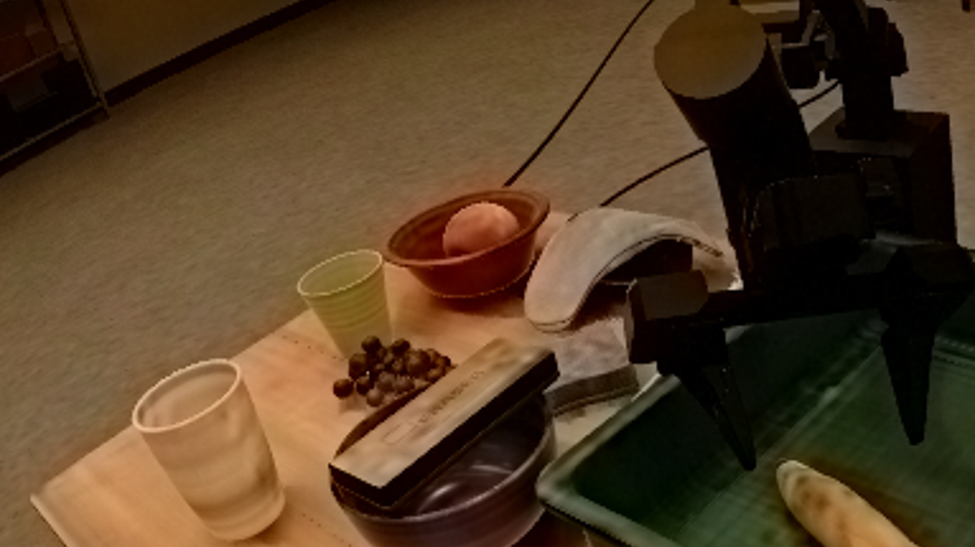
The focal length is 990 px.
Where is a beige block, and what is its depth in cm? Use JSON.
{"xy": [406, 454], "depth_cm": 55.8}
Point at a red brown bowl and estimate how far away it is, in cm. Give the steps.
Position in the image: (533, 209)
Endpoints: (405, 266), (544, 220)
Size in pixels = sqrt((544 - 405)^2 + (266 - 220)^2) = 146 px
Actual size: about 13.0 cm
Distance from the camera = focal length * actual size / size in pixels = 990 * 13.0 / 146 = 88.2 cm
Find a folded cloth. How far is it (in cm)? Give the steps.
Position in the image: (566, 286)
Endpoints: (524, 293), (684, 221)
Size in pixels = sqrt((684 - 524)^2 + (293 - 221)^2) = 175 px
Actual size: about 14.9 cm
Distance from the camera = focal length * actual size / size in pixels = 990 * 14.9 / 175 = 84.3 cm
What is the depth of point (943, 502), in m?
0.53
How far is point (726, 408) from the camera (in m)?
0.48
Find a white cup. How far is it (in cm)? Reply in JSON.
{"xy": [202, 438], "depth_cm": 62.9}
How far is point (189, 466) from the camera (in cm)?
63.8
